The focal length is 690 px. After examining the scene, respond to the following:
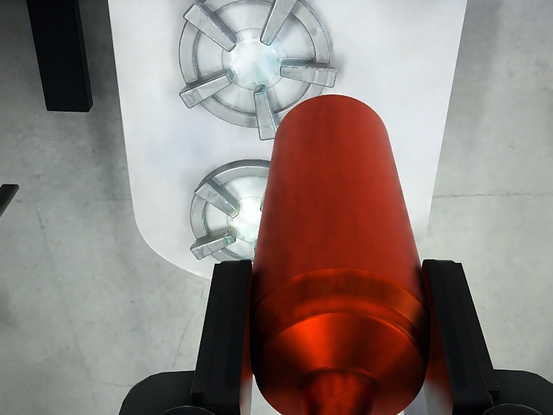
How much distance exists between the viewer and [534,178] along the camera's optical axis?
1.178m

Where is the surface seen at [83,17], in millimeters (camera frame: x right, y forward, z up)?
(-292, 1059, 288)

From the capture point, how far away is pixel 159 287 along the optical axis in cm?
136.1

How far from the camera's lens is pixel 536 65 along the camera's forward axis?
1.063 meters

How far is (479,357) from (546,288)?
1311 mm

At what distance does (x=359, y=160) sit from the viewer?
15.2 centimetres

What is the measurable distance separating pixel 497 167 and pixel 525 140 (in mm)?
66

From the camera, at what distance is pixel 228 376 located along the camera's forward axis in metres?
0.107

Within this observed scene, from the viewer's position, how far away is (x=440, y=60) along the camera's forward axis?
599 mm

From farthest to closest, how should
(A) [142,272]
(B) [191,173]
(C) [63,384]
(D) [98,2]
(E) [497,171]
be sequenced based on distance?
(C) [63,384], (A) [142,272], (E) [497,171], (D) [98,2], (B) [191,173]

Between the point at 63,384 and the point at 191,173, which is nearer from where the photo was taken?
the point at 191,173

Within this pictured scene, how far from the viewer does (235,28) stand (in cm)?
58.3

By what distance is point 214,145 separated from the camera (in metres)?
0.658

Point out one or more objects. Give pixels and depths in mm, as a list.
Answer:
- red sauce bottle (333, 259): 120 mm

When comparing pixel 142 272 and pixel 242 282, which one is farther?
pixel 142 272

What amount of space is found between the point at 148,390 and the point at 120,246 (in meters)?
1.230

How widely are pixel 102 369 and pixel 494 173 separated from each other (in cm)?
91.3

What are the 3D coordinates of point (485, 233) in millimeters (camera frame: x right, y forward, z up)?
(384, 1249, -47)
